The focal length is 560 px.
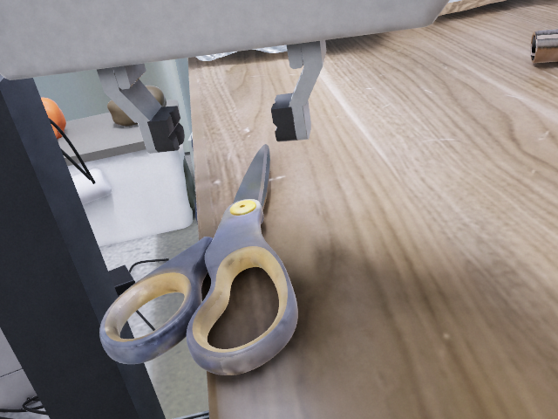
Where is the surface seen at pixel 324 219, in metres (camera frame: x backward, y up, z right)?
(-0.292, -0.005, 0.024)

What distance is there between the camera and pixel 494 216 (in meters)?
0.271

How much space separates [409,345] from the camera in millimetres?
210

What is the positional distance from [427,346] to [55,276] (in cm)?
70.6

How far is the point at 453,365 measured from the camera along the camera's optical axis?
7.84 inches

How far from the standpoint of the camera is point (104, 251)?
6.404ft

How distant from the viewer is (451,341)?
0.684 feet

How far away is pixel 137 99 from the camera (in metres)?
0.261

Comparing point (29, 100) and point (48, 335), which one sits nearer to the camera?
point (29, 100)

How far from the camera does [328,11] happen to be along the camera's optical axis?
0.214 metres

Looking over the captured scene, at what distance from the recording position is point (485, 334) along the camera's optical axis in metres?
0.209

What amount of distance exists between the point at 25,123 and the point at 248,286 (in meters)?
0.589

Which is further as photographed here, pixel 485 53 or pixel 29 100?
pixel 29 100

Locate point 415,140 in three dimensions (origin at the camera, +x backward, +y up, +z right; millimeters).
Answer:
(-354, 43, 85)

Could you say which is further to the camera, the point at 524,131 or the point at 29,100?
the point at 29,100

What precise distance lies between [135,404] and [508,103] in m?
0.816
